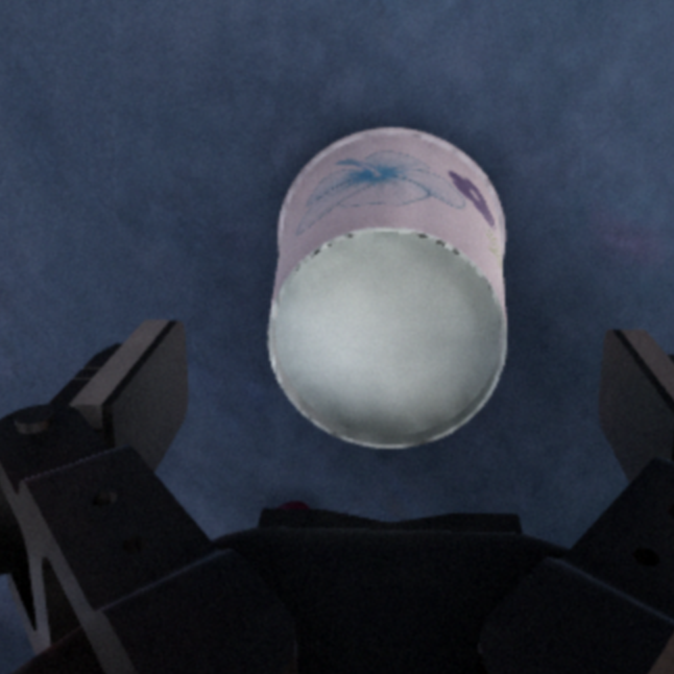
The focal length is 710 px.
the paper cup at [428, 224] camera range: 15.1 cm
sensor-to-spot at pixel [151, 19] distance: 20.8 cm
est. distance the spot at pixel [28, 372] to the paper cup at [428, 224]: 17.2 cm
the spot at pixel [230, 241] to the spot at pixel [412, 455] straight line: 10.0 cm
